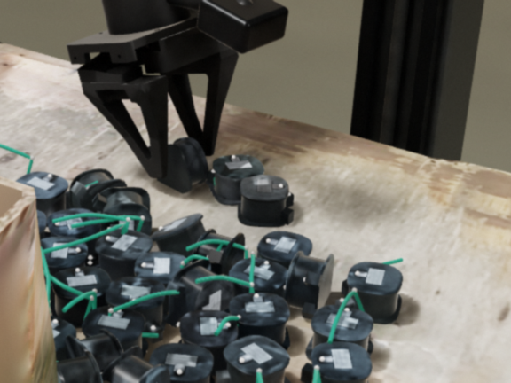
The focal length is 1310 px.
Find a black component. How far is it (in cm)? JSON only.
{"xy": [189, 158], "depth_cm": 89.8}
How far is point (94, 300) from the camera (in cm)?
74.9
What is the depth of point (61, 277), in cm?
77.0
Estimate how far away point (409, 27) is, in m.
1.379
